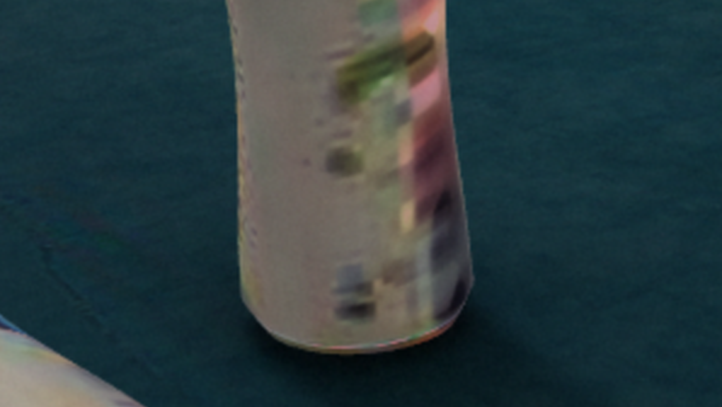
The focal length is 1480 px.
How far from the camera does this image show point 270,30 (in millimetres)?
377

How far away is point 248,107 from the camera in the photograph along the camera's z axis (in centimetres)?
39.3

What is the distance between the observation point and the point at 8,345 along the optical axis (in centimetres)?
29.0

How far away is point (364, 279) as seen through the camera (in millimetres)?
395

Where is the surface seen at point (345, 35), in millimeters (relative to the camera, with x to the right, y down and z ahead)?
(-4, -42, 372)

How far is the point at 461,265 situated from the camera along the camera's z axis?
41.5 cm

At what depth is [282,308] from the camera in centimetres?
40.6

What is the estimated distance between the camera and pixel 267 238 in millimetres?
401

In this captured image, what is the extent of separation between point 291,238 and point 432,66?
2.31 inches

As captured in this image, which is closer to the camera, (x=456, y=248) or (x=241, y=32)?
(x=241, y=32)

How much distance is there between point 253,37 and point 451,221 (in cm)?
7.5

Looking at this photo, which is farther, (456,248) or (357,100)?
(456,248)

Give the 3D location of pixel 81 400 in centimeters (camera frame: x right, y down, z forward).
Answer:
(-4.9, 3.5, 26.6)

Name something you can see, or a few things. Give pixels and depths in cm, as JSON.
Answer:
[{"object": "white bottle", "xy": [367, 158], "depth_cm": 38.5}]

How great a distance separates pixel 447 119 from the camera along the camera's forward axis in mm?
403

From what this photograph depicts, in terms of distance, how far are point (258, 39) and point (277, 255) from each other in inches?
2.32

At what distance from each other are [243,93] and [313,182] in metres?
0.031
